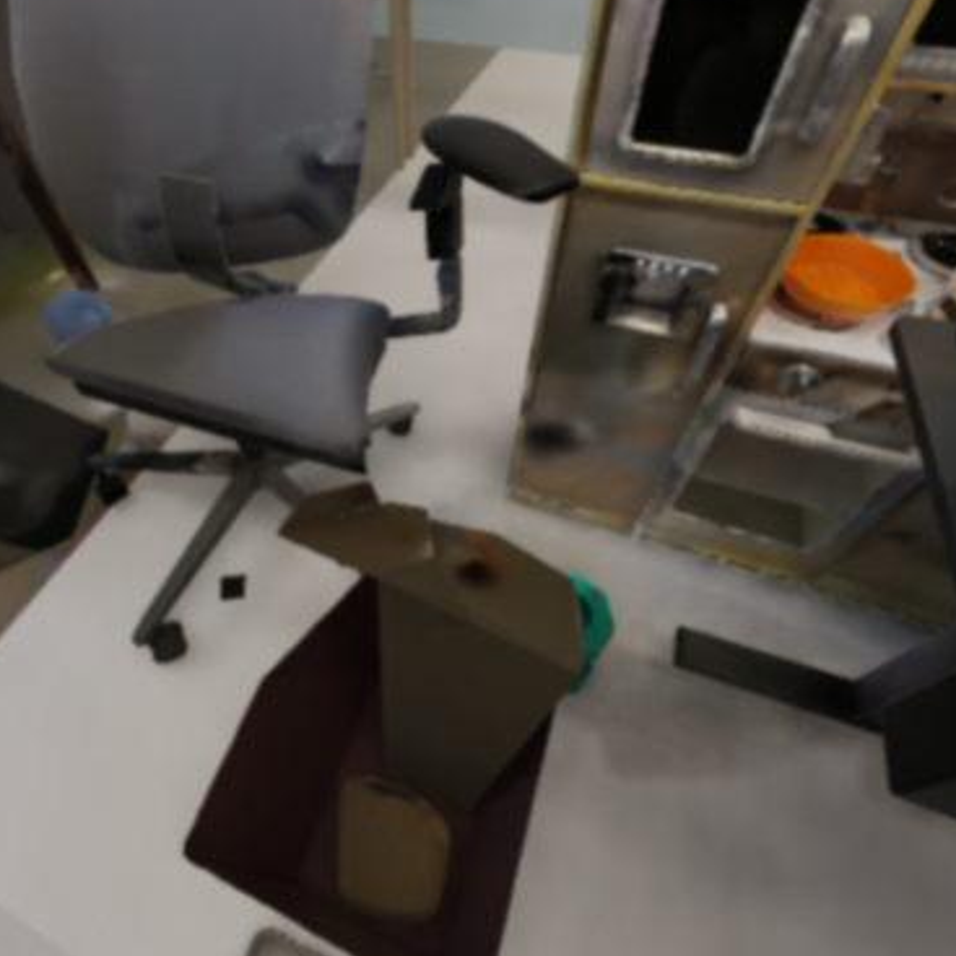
<question>Width of the tan block located at [401, 827] greater than 26 cm?</question>
<answer>Nope</answer>
<question>Between the tall carton located at [479, 635] and the tan block located at [401, 827], which is nearer the lens?</question>
<answer>The tall carton</answer>
<question>Out of the oven door located at [752, 466] and the cabinet door located at [736, 79], which is closer in?</question>
<answer>The cabinet door</answer>
<question>Determine the distance from the cabinet door located at [736, 79] to the refrigerator door located at [629, 364]. [cm]</question>
<answer>40.1 cm</answer>
